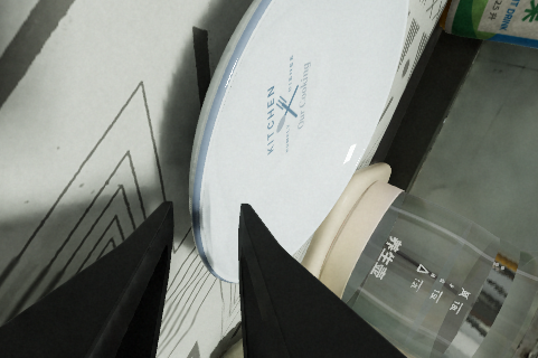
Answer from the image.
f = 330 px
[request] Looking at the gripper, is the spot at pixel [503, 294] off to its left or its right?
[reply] Right.
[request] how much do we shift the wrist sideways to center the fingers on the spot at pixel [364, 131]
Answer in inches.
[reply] 3.9 in right.
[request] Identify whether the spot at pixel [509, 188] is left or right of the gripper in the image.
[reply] Right.
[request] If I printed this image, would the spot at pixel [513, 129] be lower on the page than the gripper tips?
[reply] Nope.
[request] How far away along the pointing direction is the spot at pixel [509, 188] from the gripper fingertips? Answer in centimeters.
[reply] 20.9 cm.
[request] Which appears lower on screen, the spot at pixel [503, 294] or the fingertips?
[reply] The spot at pixel [503, 294].
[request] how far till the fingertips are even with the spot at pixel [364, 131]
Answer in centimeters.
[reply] 10.8 cm.
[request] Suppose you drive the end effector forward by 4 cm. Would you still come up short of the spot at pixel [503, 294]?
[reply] Yep.
